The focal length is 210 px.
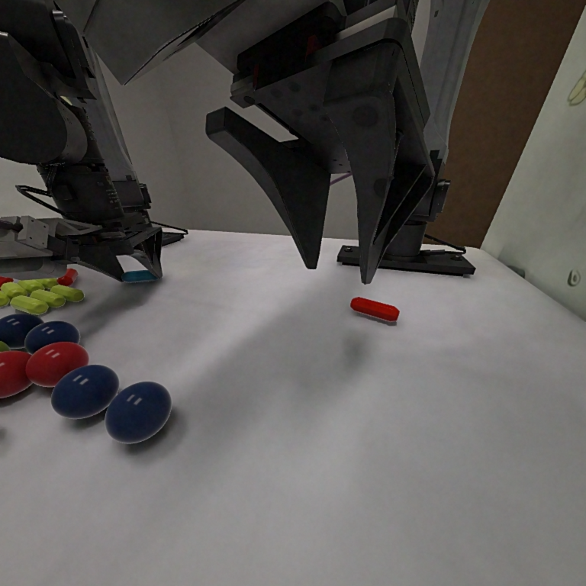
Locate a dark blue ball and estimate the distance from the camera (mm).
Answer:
(133, 409), 120 mm

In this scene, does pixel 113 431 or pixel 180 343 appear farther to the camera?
pixel 180 343

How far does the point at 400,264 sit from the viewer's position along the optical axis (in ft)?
1.16

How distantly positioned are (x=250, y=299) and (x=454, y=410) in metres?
0.23

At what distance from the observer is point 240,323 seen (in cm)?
24.0

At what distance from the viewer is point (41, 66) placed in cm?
17.0

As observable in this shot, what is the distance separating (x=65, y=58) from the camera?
19.0 cm

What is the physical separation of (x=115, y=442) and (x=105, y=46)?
18.8 cm

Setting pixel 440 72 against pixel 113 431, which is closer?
pixel 113 431

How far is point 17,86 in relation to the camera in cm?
14.1

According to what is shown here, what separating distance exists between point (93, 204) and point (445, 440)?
14.84 inches

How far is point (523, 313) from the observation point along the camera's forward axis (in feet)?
0.80

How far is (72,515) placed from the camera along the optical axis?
0.343 ft

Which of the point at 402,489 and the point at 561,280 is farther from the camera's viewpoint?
the point at 561,280

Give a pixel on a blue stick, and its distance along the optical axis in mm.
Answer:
[140, 277], 334 mm

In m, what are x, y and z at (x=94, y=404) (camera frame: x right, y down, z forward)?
(-0.128, 0.072, 0.138)

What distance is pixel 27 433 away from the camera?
0.14 metres

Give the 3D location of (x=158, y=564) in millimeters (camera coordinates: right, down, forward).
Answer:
(-57, 115, 91)

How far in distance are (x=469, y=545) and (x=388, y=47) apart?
7.42 inches

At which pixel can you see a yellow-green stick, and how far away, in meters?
(73, 294), 0.281 meters
